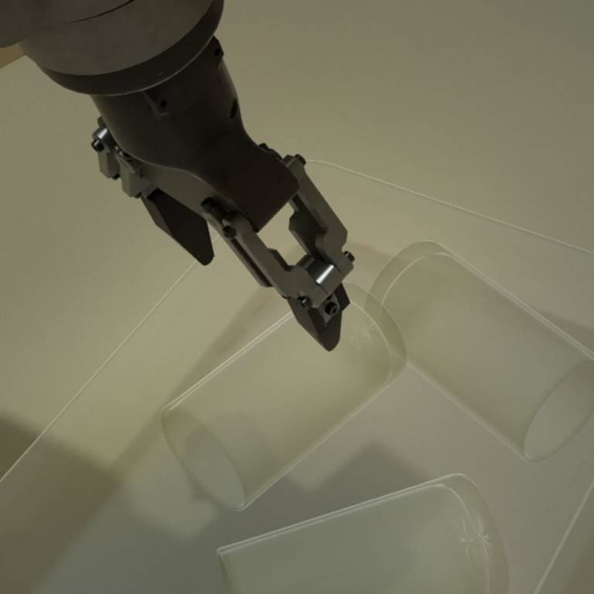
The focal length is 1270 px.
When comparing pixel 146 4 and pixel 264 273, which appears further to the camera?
pixel 264 273

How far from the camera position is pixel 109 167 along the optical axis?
21.04 inches

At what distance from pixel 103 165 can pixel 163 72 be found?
128 mm

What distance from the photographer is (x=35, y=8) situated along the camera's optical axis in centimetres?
38.0

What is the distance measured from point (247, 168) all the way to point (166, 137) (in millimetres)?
34

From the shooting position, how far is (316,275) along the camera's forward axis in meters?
0.496

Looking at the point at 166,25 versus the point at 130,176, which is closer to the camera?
the point at 166,25

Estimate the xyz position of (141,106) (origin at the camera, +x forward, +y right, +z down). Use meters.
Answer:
(0.437, -0.053, -0.065)

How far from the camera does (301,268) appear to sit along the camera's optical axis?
0.488 m

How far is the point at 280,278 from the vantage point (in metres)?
0.484

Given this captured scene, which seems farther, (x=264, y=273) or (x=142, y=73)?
(x=264, y=273)

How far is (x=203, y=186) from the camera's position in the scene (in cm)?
47.8

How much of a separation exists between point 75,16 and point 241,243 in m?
0.122

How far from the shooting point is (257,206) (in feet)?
1.533

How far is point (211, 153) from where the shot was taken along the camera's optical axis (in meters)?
0.464

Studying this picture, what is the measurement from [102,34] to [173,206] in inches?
7.06

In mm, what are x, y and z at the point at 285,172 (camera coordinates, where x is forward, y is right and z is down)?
(472, -4, -46)
